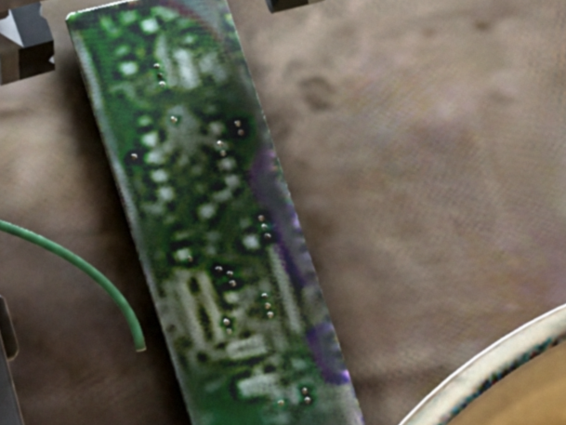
1. Checking: how far is the green circuit board located at (162, 115) from my camera right now in metres? Tell me briefly.
Looks like 1.24 metres.
2. is the spot at (514, 98) closer than 2 metres to the camera
(yes/no)
yes
3. Range to the spot at (488, 49) in metres? Tell me briefly.
Roughly 1.26 metres from the viewpoint.
4. Compute the depth of the spot at (332, 296) in camera coordinates. Measure in metres. Answer in a sentence.
It's 1.23 metres away.
5. Does the gap between the lens and the spot at (202, 71) exceed 1 metre? (yes/no)
yes
6. Less than 0.69 metres between the lens and the spot at (262, 89)? (yes/no)
no
7. The spot at (430, 231) is how far from the camera in metres? Tell me briefly.
Maybe 1.24 metres.
8. Compute the depth of the spot at (243, 38) in camera coordinates. Measure in metres. Tell me briefly.
About 1.26 metres.
